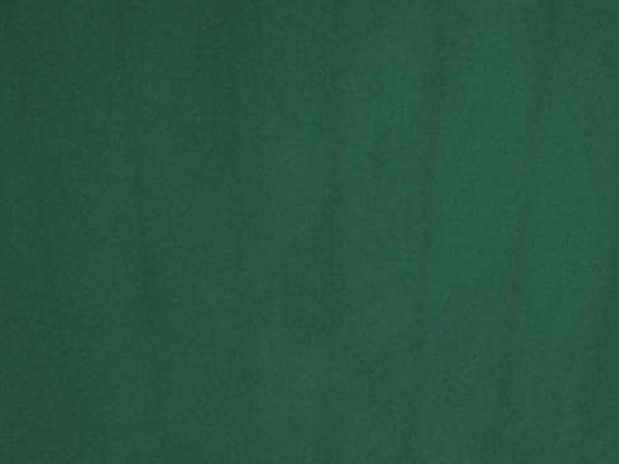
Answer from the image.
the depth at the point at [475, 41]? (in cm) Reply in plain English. The point at [475, 41] is at a depth of 7 cm.
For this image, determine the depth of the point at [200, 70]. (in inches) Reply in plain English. The point at [200, 70] is at a depth of 3 in.
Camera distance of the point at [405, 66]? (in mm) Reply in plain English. The estimated depth of the point at [405, 66] from the camera is 73 mm.
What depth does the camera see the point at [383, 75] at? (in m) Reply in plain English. The distance between the lens and the point at [383, 75] is 0.07 m.
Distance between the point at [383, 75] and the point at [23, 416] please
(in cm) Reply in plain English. The real-world distance between the point at [383, 75] and the point at [23, 416] is approximately 4 cm.
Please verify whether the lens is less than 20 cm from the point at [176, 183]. yep
